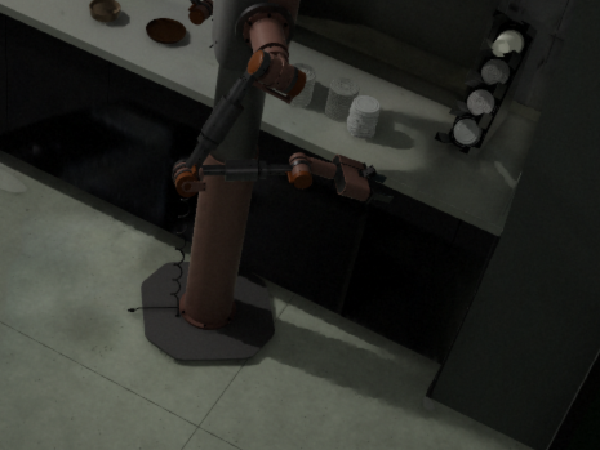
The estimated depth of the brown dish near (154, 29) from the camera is 4.13 meters.
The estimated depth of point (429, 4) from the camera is 4.00 meters.
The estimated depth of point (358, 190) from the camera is 3.30 meters.
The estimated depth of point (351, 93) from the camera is 3.88 meters.
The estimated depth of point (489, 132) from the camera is 3.94 meters.
